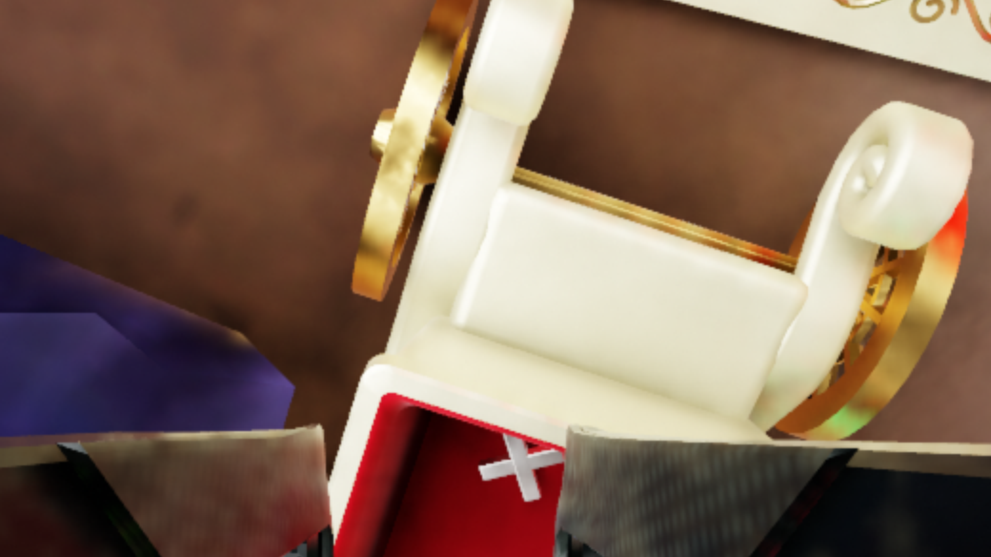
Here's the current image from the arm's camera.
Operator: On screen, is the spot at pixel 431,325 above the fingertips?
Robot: yes
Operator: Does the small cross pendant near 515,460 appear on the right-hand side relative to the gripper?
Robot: yes
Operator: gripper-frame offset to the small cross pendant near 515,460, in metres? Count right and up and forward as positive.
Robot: (0.013, -0.021, 0.055)
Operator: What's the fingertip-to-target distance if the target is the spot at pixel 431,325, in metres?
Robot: 0.054
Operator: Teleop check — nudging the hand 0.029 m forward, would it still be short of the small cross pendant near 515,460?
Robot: yes
